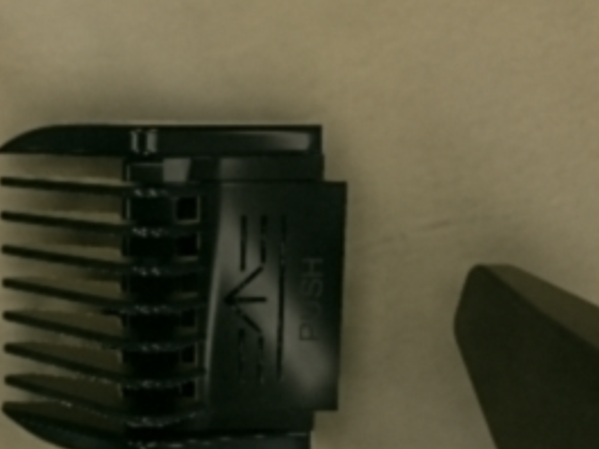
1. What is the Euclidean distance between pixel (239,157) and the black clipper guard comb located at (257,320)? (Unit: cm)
2.2 centimetres.
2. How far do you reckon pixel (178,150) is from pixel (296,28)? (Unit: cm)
2.8 centimetres.
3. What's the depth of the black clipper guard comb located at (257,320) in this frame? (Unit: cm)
8.8 centimetres.
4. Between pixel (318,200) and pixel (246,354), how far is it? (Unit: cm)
2.3 centimetres.
